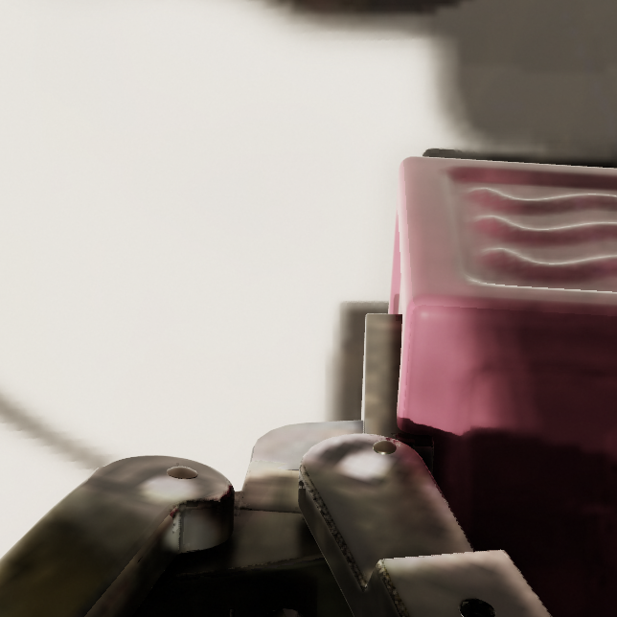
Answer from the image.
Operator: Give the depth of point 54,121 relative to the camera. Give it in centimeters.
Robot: Roughly 18 cm
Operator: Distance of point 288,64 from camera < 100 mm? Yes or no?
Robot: No
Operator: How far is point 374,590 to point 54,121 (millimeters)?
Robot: Roughly 108 mm
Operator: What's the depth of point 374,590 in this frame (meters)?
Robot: Roughly 0.10 m
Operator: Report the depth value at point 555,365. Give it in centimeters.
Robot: Roughly 12 cm
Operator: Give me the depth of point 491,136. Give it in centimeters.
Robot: Roughly 18 cm
